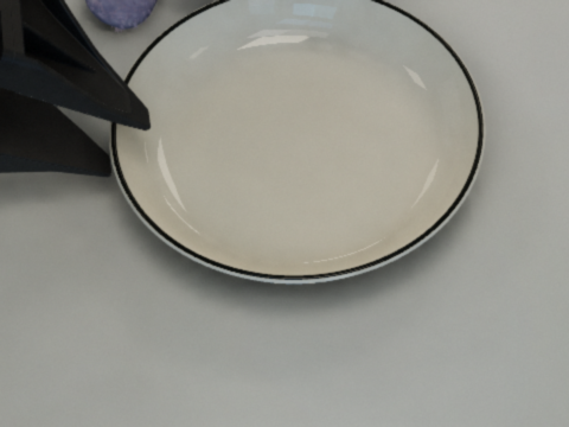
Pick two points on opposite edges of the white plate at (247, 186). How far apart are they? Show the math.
Real span ≈ 18.4 cm
Opposite edges: (109, 141), (484, 141)
Apparent span = 484 - 109 = 375 px
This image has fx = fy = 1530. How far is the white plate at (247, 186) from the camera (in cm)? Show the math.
Depth = focal length × real span / apparent span = 1530 × 18.4 / 375 = 75.1 cm
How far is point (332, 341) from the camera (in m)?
0.718
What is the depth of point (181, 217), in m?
0.740
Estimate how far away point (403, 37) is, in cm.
79.2
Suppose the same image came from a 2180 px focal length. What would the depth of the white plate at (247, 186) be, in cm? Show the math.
Depth = focal length × real span / apparent span = 2180 × 18.4 / 375 = 107.0 cm
